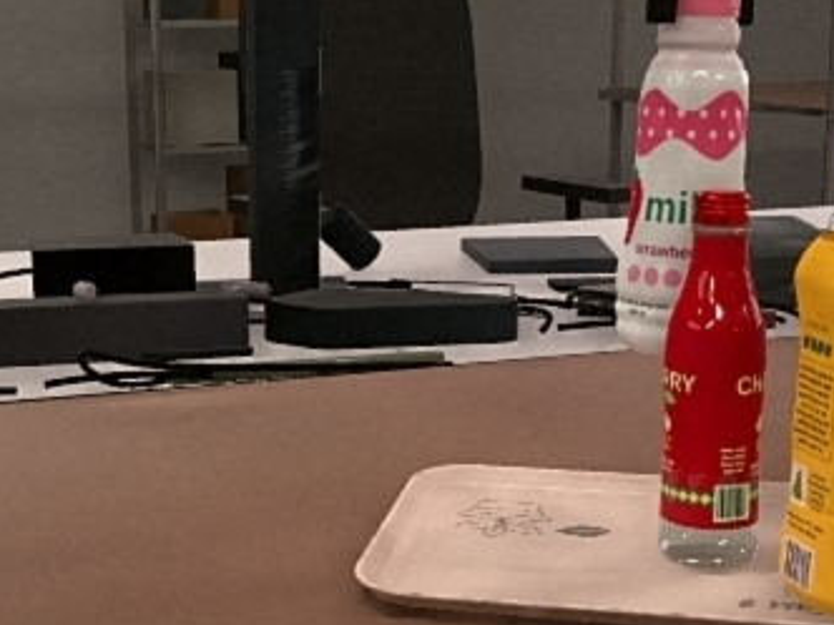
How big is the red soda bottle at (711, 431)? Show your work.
True size ≈ 17.3 cm
Endpoints: (706, 569), (720, 226)
Apparent size = sqrt((720 - 706)^2 + (569 - 226)^2) = 343 px
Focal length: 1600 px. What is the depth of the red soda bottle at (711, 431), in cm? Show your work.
Distance from the camera = focal length * true size / apparent size = 1600 * 17.3 / 343 = 80.7 cm
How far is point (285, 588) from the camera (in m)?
0.803
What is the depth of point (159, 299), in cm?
132.4
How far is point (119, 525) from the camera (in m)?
0.903
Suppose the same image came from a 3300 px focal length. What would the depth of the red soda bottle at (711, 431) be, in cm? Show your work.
Distance from the camera = focal length * true size / apparent size = 3300 * 17.3 / 343 = 166.4 cm
